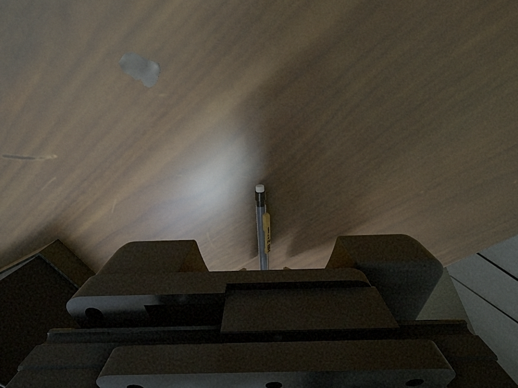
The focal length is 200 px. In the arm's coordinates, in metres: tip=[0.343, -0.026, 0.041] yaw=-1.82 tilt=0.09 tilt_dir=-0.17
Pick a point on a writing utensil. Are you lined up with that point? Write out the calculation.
Writing utensil: pixel (259, 198)
Spot straight below the gripper: (264, 263)
Gap right in the image ≈ -0.003 m
Gap up in the image ≈ 0.060 m
Image right, in the arm's axes = (cos(yaw), sin(yaw)) = (cos(-1.82), sin(-1.82)) = (-0.247, -0.969)
Image up, in the arm's axes = (-sin(yaw), cos(yaw)) = (0.969, -0.247)
Move = gap right · image right + gap up · image up = -0.003 · (-0.247, -0.969) + 0.060 · (0.969, -0.247) = (0.059, -0.012) m
New position = tip + move = (0.343, -0.026) + (0.059, -0.012) = (0.402, -0.038) m
Distance to move = √(0.059² + (-0.012)²) = 0.060 m
Lined up (within 0.02 m)? 0.060 ≥ 0.02, so no
